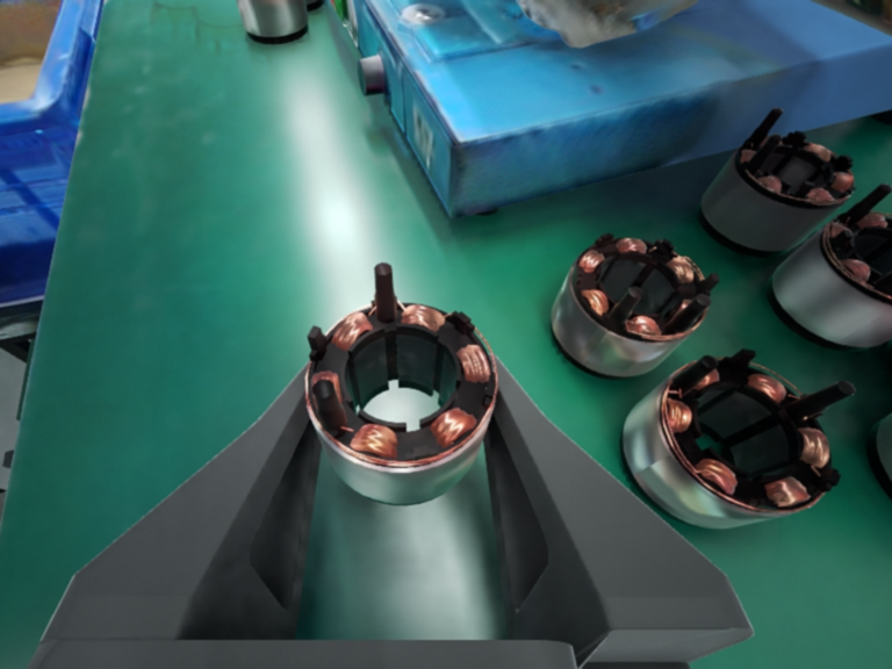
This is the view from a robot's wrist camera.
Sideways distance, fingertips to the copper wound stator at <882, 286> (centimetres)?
17.4 to the right
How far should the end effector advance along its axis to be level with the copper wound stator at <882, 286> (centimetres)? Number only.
3.8
